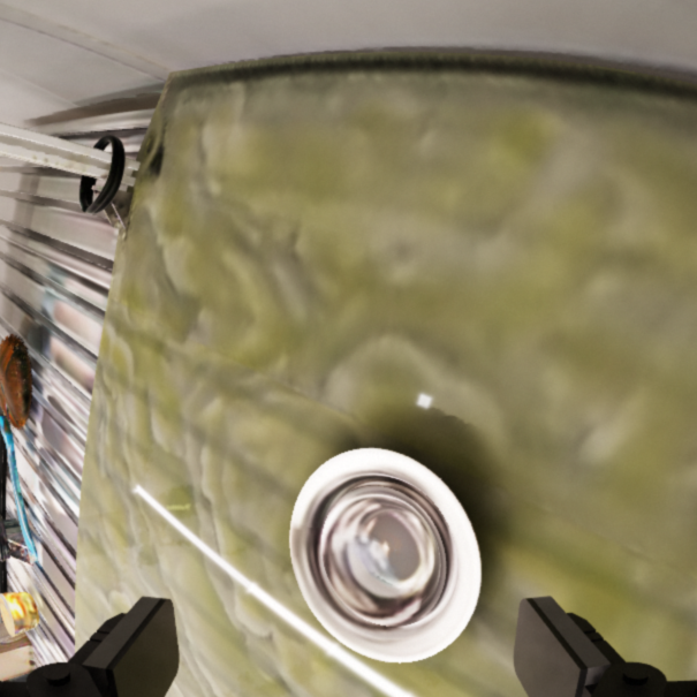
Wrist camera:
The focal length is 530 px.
> Judging by depth only, is the spot at 217,86 nearer to the viewer than the clear cup at 5,615?
Yes.
> Range to the brush at 20,374 (mm)?
466 millimeters.
> Could you estimate how far the spot at 39,624 is from the camera (mm)?
519 millimeters.
> depth from camera for the spot at 103,273
I need it in mm.
413 millimeters.
> distance camera the spot at 586,255
I need it in mm.
196 millimeters.
